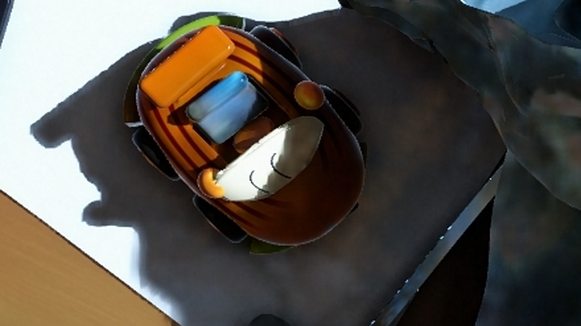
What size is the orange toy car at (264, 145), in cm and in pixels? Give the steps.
True size ≈ 12.2 cm
Opposite edges: (161, 40), (339, 222)
Size in pixels = √((339 − 161)² + (222 − 40)²) = 255 px
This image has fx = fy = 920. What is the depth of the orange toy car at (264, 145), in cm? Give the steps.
Distance = focal length × true size / size in pixels = 920 × 12.2 / 255 = 44.0 cm
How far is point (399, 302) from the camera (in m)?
0.449
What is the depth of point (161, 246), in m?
0.467
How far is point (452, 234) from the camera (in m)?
0.454
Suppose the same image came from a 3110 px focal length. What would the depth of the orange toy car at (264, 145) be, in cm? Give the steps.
Distance = focal length × true size / size in pixels = 3110 × 12.2 / 255 = 148.8 cm
